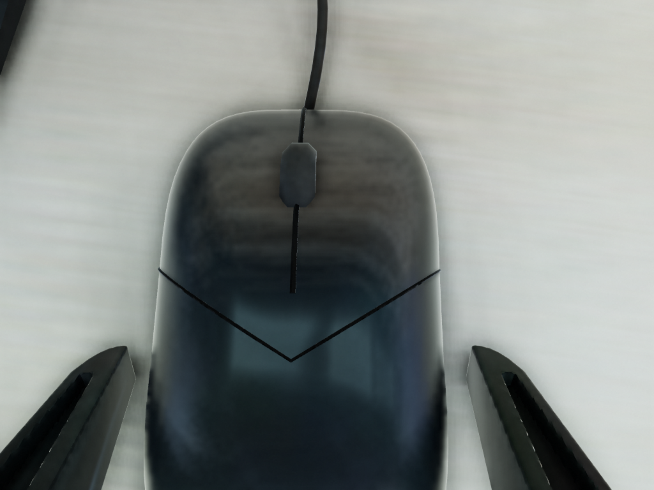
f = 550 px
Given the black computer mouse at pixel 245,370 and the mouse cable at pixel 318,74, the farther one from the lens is the mouse cable.
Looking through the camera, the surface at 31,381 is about 0.11 m away.
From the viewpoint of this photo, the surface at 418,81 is 0.12 m away.
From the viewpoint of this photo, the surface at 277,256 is 0.09 m away.
